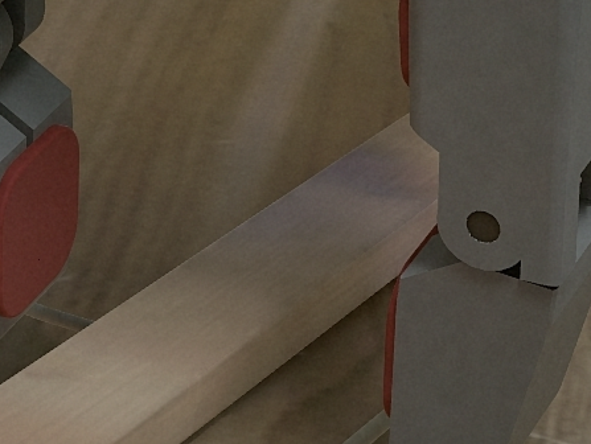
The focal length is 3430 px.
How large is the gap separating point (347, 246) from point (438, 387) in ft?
0.396

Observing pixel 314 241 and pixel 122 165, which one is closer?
pixel 314 241

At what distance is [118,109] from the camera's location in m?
0.802

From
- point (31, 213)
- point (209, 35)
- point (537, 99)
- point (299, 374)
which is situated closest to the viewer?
point (537, 99)

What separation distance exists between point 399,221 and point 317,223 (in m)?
0.018

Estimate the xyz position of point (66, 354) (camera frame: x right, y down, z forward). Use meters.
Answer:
(-0.041, 0.024, 0.620)

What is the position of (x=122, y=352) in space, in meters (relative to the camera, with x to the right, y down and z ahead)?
(-0.032, 0.024, 0.624)

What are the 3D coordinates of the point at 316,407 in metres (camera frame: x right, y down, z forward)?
(0.004, 0.035, 0.642)

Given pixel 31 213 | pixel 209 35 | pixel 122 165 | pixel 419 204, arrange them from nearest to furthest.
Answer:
pixel 31 213
pixel 419 204
pixel 122 165
pixel 209 35

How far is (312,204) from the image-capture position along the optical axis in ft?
2.330

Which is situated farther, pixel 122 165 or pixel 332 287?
pixel 122 165

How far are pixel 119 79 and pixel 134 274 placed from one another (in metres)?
0.132

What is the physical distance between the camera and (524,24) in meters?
0.529

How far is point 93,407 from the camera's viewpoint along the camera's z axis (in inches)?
23.56

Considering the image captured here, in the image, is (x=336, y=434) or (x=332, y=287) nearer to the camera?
(x=336, y=434)

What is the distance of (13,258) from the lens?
0.603 m

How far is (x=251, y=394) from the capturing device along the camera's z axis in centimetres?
64.5

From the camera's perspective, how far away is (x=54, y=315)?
0.650 meters

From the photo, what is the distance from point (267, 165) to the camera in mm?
773

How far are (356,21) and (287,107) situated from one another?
81 millimetres

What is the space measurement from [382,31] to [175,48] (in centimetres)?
6.2

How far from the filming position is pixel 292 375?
65.6 centimetres

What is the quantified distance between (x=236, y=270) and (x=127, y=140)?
0.117 meters
